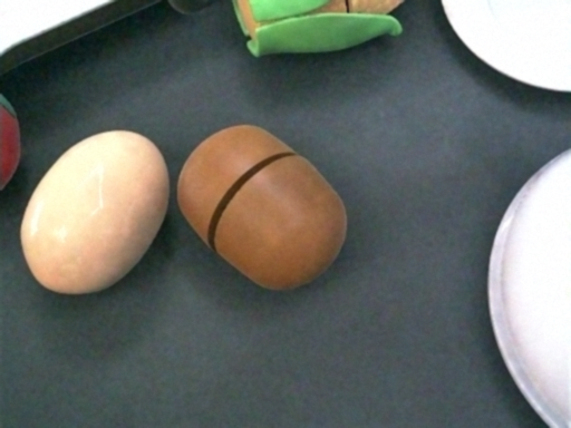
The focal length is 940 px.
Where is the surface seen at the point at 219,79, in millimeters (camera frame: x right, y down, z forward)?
(-26, -53, 372)

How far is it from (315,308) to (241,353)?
0.030 meters

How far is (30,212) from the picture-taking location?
1.009 ft

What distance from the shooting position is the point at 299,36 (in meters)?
0.347

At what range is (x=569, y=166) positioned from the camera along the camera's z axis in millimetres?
299

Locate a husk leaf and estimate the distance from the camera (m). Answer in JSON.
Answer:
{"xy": [341, 26], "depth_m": 0.347}

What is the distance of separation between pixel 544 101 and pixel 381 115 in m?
0.062

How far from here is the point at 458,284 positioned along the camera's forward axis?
0.331m

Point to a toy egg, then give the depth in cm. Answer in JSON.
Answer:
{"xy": [75, 225], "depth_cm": 30.0}

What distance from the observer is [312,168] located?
0.314 m

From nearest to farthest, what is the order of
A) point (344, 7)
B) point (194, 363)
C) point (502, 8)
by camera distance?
point (194, 363) → point (344, 7) → point (502, 8)

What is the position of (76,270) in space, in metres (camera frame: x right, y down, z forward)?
(-0.067, 0.018, 0.303)

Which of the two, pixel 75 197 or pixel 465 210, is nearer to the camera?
pixel 75 197

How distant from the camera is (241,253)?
303 millimetres

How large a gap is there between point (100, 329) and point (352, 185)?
10.5 centimetres

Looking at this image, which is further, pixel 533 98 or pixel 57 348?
pixel 533 98

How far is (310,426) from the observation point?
0.312m

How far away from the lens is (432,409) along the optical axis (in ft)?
1.026

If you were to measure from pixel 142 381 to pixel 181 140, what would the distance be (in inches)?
3.71
